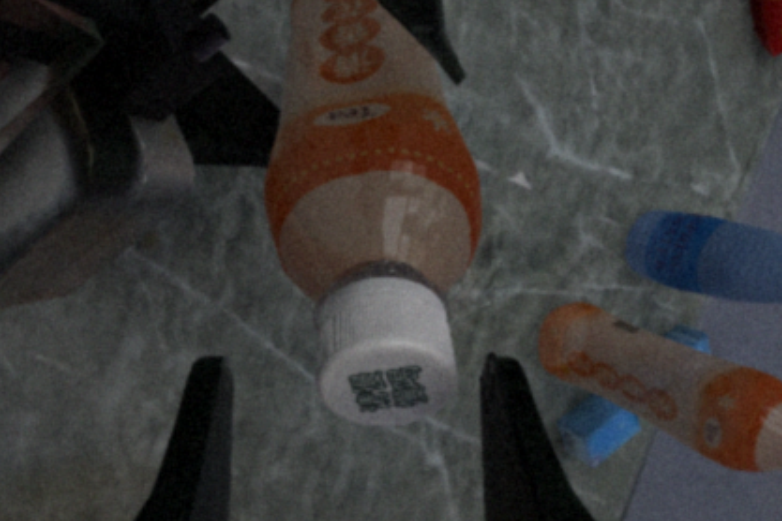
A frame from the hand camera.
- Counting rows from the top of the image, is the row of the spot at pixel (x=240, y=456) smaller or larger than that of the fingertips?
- larger
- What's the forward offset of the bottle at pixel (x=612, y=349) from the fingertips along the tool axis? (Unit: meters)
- 0.202 meters
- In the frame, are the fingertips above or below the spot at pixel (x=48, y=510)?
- above
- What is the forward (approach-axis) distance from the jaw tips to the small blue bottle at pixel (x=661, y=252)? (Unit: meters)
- 0.283 meters
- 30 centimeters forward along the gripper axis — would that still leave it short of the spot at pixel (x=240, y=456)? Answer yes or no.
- no
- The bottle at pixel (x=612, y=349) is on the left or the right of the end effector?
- right
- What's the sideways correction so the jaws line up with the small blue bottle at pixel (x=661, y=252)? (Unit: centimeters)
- right: 25.9 centimeters
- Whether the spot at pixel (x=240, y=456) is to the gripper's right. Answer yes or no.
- no
